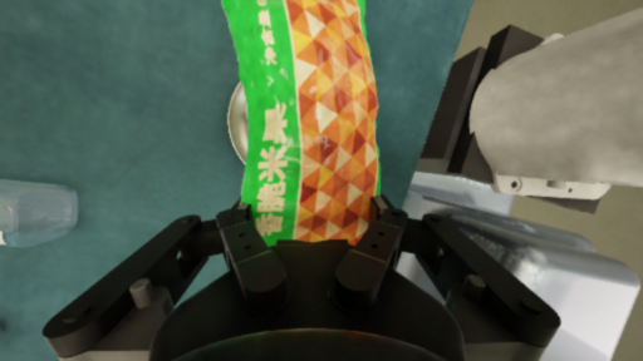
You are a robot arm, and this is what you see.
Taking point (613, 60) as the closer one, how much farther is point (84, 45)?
5.8cm.
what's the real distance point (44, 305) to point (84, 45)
27.7cm.
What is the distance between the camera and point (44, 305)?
22.1cm.
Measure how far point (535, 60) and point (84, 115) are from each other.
44.4cm.
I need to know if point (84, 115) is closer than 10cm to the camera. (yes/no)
No.
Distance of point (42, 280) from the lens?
21.8cm.
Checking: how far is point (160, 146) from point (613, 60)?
38.2cm.
